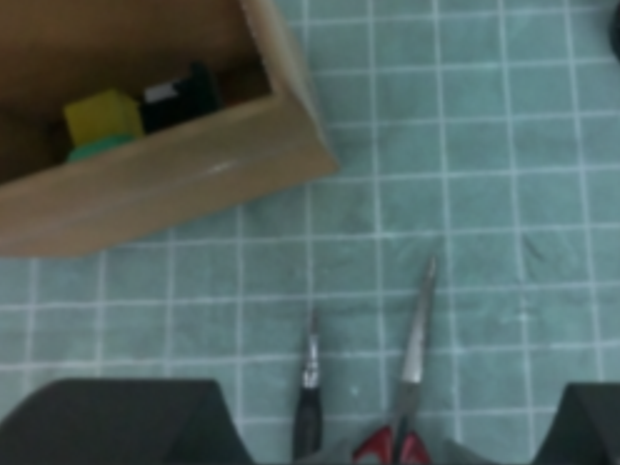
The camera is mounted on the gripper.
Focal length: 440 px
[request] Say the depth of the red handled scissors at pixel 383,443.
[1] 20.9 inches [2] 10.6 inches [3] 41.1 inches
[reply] [2] 10.6 inches
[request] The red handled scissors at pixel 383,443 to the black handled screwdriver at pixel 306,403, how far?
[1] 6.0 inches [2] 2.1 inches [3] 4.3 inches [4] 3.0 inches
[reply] [2] 2.1 inches
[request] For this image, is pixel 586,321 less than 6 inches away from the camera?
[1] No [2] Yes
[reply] [1] No
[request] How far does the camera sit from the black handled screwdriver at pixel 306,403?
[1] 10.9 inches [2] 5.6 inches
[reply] [1] 10.9 inches
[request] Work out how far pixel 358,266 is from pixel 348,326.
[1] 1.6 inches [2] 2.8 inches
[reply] [1] 1.6 inches
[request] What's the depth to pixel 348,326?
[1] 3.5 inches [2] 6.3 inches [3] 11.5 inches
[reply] [3] 11.5 inches
